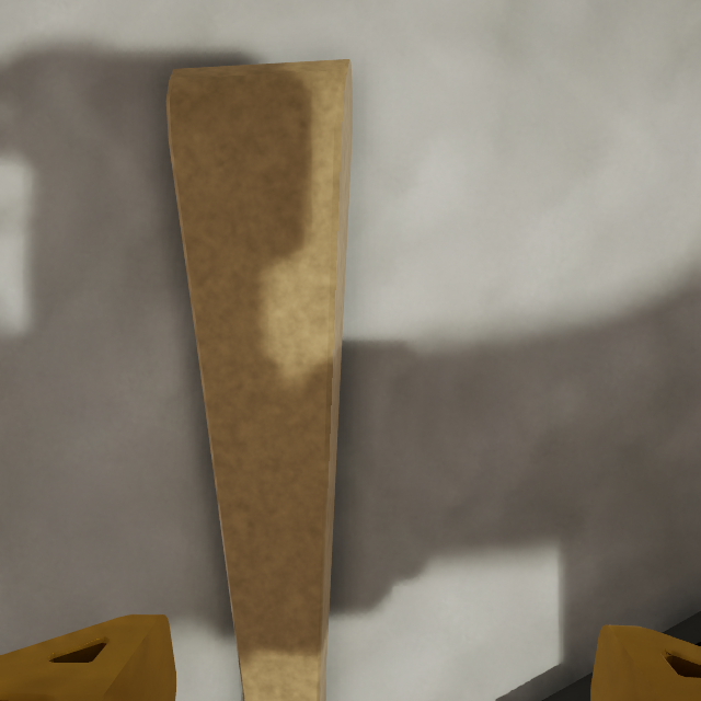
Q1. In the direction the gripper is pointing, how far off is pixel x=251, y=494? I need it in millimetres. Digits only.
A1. 70

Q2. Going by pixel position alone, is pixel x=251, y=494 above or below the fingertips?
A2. Above

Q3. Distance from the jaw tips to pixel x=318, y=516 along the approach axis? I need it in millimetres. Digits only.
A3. 68

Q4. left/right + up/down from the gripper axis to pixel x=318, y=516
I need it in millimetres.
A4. 14 left, then 33 down

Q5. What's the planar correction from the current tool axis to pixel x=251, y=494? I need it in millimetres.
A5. 30 left, then 29 down

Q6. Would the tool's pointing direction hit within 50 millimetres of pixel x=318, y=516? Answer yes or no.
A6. Yes

